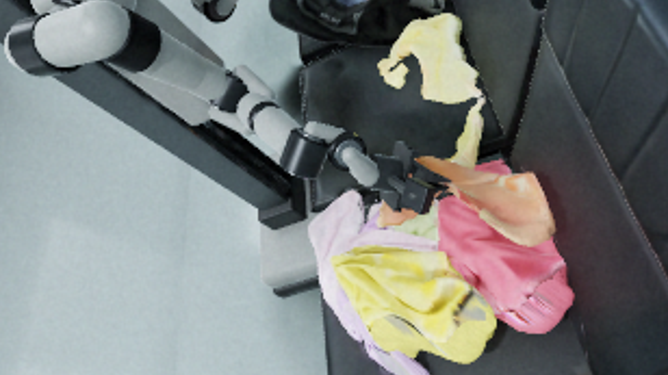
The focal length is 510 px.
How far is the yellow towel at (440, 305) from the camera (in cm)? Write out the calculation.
Physical size ≈ 26.6 cm
Edges: (347, 295), (494, 312)
Apparent size = √((494 − 347)² + (312 − 295)²) = 148 px
Distance = focal length × physical size / apparent size = 510 × 26.6 / 148 = 91.7 cm
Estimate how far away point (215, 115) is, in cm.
94.8
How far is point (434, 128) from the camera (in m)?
1.193
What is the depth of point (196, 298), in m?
1.866
